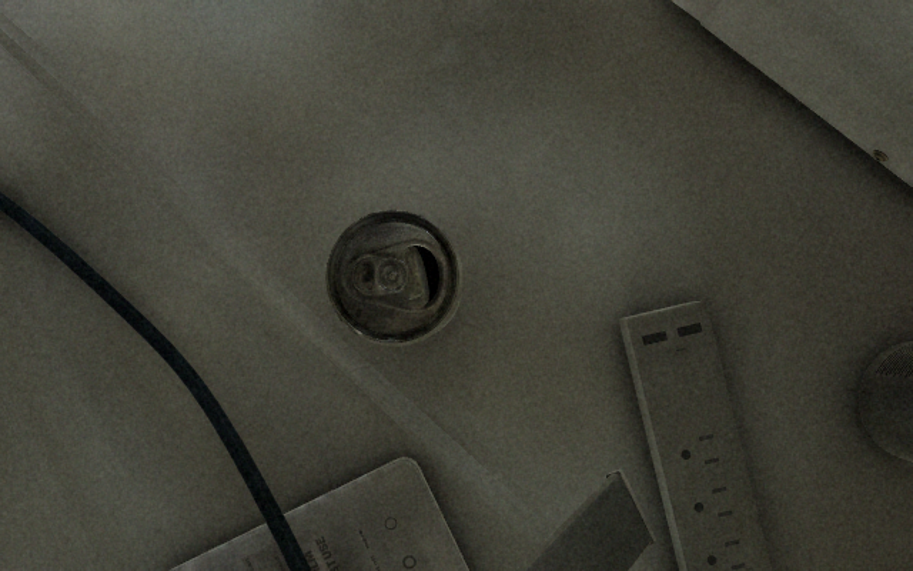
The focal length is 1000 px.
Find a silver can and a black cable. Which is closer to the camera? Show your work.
Silver can: pixel (411, 256), depth ≈ 40.8 cm
Black cable: pixel (253, 471), depth ≈ 46.1 cm
Comparison: 40.8 < 46.1
Closer to the camera: silver can
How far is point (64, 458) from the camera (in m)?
0.557
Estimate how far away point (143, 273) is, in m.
0.560
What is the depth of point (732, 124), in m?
0.562
